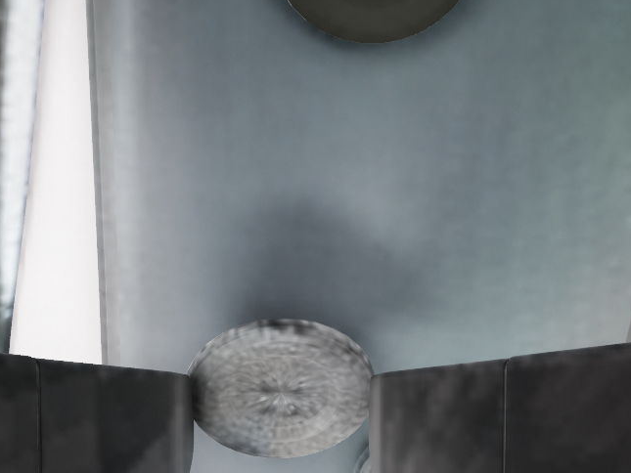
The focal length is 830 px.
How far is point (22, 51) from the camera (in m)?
0.108
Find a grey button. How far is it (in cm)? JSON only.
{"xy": [296, 398], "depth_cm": 10.9}
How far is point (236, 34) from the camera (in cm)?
10.3
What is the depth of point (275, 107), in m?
0.107
